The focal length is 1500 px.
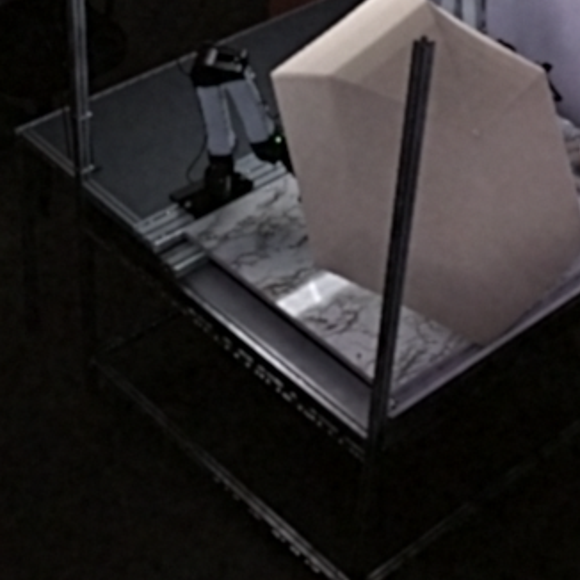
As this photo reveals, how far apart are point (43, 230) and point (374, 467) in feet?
6.112

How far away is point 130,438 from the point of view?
4.132 m

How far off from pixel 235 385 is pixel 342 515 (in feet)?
1.794

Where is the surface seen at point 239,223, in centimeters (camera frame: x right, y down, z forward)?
(-12.3, -16.2, 365.0)

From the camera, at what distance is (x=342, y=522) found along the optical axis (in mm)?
3954

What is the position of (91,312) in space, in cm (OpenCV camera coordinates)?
(-53.1, 5.9, 404.5)

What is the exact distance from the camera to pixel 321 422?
3.357 meters

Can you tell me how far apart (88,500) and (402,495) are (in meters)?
0.831

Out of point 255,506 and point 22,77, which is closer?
point 255,506

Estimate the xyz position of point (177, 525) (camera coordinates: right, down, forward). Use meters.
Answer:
(-0.291, 0.607, 3.916)

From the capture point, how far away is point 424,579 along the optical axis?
12.567 ft

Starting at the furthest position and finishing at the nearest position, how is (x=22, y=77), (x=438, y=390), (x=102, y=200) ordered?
(x=22, y=77) > (x=102, y=200) > (x=438, y=390)

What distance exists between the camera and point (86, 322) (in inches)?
159.52

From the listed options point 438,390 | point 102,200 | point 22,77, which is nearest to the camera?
point 438,390

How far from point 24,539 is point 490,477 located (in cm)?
124.7

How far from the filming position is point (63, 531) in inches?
152.89

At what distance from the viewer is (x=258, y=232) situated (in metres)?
3.629

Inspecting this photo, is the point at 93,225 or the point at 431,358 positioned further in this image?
the point at 93,225

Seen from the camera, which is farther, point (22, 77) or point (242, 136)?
point (22, 77)

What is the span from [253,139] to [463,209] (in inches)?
21.83

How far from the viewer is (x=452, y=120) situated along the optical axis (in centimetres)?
333.8

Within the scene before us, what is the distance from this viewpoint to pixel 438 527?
148.18 inches

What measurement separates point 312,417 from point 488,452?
93.8cm
